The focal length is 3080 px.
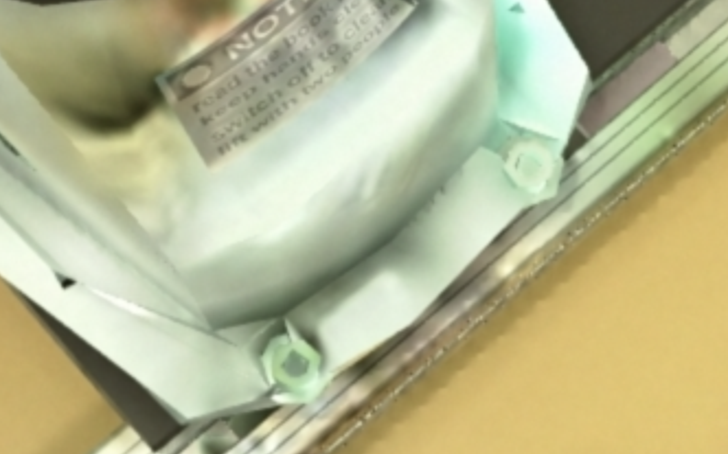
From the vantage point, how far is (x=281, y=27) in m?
0.69

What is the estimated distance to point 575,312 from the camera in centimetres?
82.4

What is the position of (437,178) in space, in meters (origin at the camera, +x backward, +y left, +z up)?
(-0.757, -0.018, 0.012)

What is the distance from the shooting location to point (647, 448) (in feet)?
2.68

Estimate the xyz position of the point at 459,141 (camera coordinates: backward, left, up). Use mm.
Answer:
(-753, -23, 21)

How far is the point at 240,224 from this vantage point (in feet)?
2.33

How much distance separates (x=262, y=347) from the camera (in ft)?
2.49

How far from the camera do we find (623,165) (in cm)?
79.3

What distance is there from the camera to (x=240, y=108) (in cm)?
69.7

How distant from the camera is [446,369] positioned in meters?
0.82

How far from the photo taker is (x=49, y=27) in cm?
68.4
